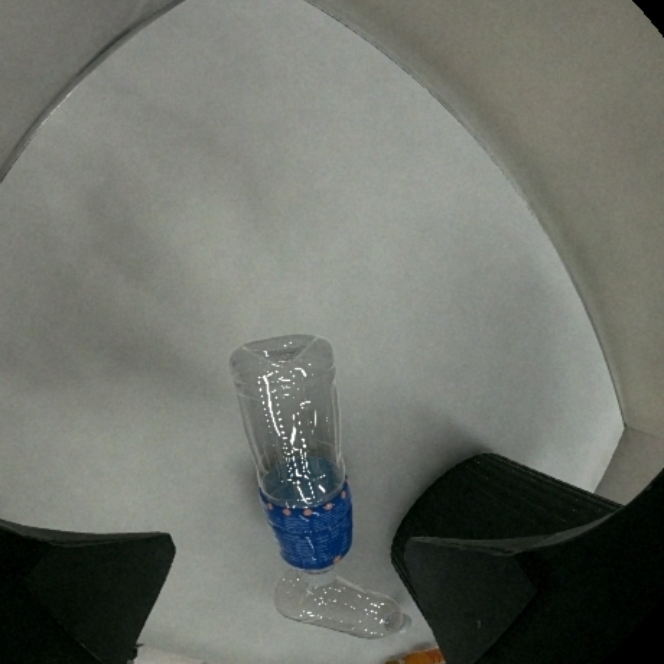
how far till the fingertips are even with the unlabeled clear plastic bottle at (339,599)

3.2 inches

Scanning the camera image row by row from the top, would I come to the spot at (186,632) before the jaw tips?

no

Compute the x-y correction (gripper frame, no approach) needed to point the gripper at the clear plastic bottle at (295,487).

right: 0.1 inches / down: 1.5 inches

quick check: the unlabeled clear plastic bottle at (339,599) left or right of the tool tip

right

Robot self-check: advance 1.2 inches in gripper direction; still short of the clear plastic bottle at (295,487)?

yes

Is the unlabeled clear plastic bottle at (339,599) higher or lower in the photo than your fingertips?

lower

